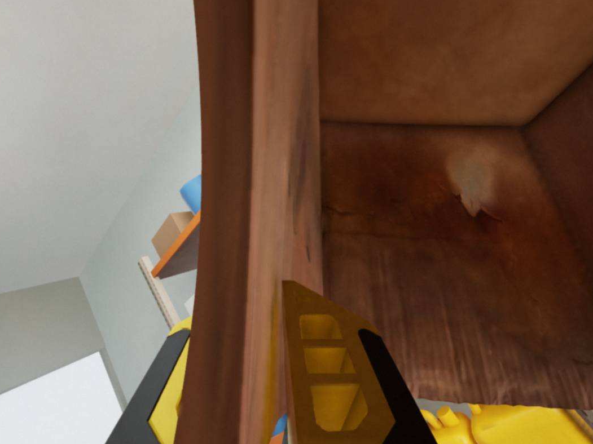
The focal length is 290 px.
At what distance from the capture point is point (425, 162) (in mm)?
384

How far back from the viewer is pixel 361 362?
72mm

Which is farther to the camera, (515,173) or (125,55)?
(125,55)

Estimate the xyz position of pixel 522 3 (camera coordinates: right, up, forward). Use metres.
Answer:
(0.212, 0.207, 0.269)

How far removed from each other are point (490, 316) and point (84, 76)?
1909mm

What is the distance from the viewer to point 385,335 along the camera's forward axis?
0.292 meters

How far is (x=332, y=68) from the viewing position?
330 mm

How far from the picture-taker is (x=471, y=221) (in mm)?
351

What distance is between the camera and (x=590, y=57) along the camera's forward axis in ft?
1.050

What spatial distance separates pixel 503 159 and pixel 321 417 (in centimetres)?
43.1

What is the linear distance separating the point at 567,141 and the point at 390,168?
20.5 cm

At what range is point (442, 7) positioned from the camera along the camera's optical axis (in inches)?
10.66

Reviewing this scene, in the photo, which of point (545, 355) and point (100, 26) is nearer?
point (545, 355)

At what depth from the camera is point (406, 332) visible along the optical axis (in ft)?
0.968

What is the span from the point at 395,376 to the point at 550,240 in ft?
1.257

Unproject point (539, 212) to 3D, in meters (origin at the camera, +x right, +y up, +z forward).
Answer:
(0.290, 0.013, 0.359)

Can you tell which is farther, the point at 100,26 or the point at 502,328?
the point at 100,26
